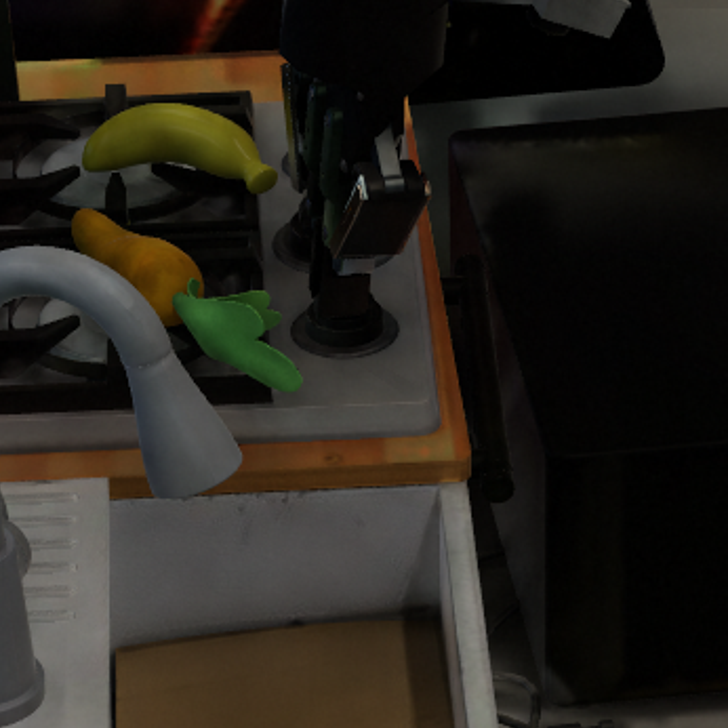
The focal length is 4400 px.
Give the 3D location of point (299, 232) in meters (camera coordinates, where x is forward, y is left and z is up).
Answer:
(2.084, 0.030, 0.062)

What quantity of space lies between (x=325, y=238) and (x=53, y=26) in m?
0.773

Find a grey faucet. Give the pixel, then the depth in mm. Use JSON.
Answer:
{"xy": [192, 428], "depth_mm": 1699}

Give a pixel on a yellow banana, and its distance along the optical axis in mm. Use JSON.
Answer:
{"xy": [217, 139], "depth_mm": 2088}

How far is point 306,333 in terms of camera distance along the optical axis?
2022mm

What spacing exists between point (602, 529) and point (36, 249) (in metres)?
1.037

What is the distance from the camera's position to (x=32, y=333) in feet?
6.533

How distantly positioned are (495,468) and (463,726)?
0.247 m

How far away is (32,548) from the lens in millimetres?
1909

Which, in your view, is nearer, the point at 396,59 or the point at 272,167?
the point at 396,59

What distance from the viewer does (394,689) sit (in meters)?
1.946

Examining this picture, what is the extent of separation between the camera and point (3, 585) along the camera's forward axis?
69.71 inches

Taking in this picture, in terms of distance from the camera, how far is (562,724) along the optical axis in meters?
2.726

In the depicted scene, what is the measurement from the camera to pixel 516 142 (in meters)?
2.986

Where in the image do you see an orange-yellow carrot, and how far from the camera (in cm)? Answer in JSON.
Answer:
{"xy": [137, 264], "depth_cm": 197.1}

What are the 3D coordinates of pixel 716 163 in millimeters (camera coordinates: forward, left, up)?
(2955, -236, 135)

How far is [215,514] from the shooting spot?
1965mm

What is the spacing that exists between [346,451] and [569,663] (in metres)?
0.792
